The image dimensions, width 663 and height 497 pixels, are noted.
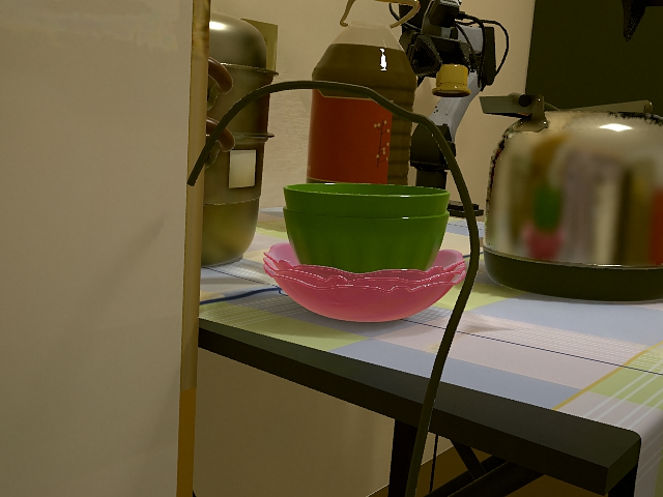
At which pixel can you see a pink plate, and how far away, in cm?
(404, 297), 61.5 cm

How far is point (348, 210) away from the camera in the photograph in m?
0.610

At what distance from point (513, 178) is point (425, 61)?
50.7 cm

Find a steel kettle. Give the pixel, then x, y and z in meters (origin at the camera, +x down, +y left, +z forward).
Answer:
(566,228), at (-0.021, -0.239, 0.769)

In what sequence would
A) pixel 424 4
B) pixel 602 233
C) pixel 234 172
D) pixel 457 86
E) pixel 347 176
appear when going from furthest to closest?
pixel 424 4
pixel 457 86
pixel 347 176
pixel 234 172
pixel 602 233

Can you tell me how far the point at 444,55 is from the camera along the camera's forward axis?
1.293m

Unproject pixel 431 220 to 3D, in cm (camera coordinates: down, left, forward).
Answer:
(-2.4, -8.3, 62.8)

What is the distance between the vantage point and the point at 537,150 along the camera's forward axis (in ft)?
2.579

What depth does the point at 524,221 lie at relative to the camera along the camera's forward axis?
2.615 feet

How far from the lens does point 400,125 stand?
3.580 feet

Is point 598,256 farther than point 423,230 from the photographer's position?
Yes

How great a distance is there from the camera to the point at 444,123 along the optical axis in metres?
1.510

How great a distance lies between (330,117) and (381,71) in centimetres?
9.6

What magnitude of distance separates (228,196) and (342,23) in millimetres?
424

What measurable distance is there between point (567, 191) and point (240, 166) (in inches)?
13.67

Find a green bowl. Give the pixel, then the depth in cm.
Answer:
(429,202), 62.5 cm

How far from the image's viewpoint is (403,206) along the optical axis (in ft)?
2.006

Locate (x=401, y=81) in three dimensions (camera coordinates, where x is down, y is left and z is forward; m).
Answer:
(-0.238, -0.099, 1.073)

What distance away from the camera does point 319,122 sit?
1098 millimetres

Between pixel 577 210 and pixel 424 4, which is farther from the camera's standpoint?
pixel 424 4
